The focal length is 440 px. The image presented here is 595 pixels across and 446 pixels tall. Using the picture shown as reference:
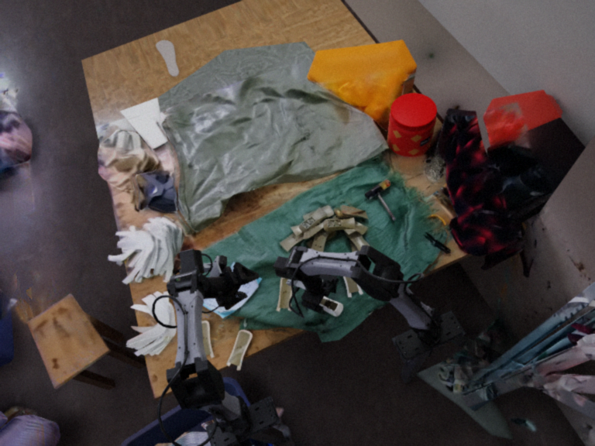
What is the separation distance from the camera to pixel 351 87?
1.746 metres

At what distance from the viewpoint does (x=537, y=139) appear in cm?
147.0

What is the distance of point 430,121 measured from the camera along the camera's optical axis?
156.2 centimetres

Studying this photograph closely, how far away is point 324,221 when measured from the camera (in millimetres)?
1558

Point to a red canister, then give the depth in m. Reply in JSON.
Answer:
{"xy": [414, 107], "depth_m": 1.601}

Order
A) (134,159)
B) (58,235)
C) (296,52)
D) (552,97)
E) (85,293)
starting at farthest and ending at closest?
(58,235) > (85,293) > (296,52) > (134,159) > (552,97)

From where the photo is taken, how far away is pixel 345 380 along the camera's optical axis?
2011mm

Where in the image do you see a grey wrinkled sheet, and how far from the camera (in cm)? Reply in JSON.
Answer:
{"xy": [253, 94], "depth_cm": 196.2}

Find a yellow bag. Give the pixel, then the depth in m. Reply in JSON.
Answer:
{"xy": [344, 77], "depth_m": 1.752}

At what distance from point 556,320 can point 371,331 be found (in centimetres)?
86.3

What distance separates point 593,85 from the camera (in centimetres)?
141.0

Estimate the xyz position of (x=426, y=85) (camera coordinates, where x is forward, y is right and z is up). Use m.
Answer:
(1.880, 0.550, 0.586)

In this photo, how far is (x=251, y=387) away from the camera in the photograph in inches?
80.53

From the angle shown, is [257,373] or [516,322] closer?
[516,322]

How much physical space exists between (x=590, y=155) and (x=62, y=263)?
99.28 inches

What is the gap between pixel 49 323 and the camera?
1829 millimetres

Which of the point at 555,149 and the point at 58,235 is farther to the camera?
the point at 58,235

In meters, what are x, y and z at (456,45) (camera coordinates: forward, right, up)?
(1.974, 0.712, 0.796)

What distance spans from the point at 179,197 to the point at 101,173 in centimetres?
41.2

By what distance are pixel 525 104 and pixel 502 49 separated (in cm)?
34.6
